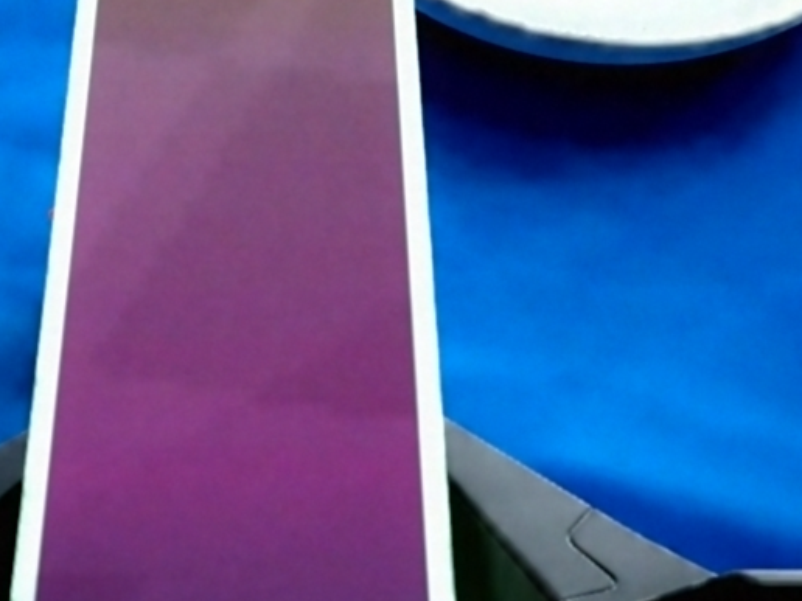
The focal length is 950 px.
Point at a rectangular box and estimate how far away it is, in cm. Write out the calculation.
Location: (237, 225)
Endpoints: (40, 330), (435, 330)
Span in the image = 435 - 40 = 395 px
True span ≈ 3.7 cm
Depth = focal length × true span / span in the image = 950 × 3.7 / 395 = 8.9 cm
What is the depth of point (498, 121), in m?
0.28
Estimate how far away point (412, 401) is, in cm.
8.6
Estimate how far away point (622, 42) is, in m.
0.25
